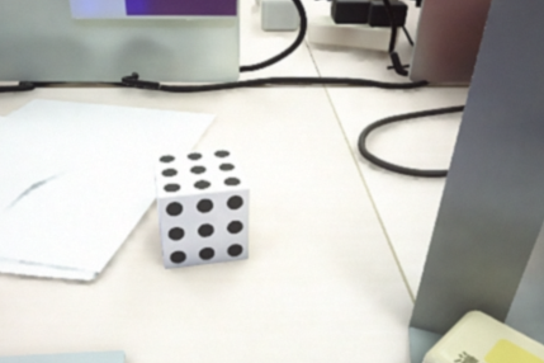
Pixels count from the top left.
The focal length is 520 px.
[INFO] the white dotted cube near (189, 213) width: 58 millimetres
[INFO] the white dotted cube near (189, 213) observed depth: 323 millimetres
